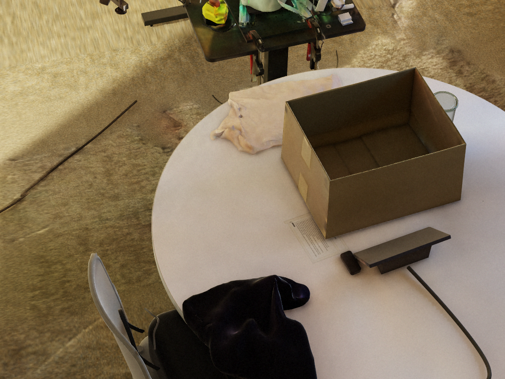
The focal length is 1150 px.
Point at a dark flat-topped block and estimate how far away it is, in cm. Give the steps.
Pixel: (413, 243)
Edges: (365, 264), (449, 234)
Span in the image = √((449 - 365)² + (264 - 234)²) = 89 px
Physical span ≈ 28.3 cm
Distance from the camera = focal length · physical span / span in the image = 1150 · 28.3 / 89 = 365.7 cm
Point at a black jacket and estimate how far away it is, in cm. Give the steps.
Pixel: (266, 341)
Edges: (195, 335), (303, 326)
Span in the image = √((303 - 195)² + (335 - 326)²) = 108 px
Physical span ≈ 31.5 cm
Distance from the camera = focal length · physical span / span in the image = 1150 · 31.5 / 108 = 335.4 cm
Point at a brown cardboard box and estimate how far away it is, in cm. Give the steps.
Pixel: (376, 171)
Edges: (289, 174), (455, 126)
Span in the image = √((455 - 289)² + (174 - 126)²) = 173 px
Physical span ≈ 54.7 cm
Distance from the camera = focal length · physical span / span in the image = 1150 · 54.7 / 173 = 363.6 cm
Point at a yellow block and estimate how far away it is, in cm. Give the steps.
Pixel: (216, 13)
Edges: (202, 13), (228, 13)
Span in the image = 228 - 202 = 26 px
Physical span ≈ 9.3 cm
Distance from the camera = focal length · physical span / span in the image = 1150 · 9.3 / 26 = 411.3 cm
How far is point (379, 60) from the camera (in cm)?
518.9
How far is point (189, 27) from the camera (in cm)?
531.5
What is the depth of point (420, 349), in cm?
333.9
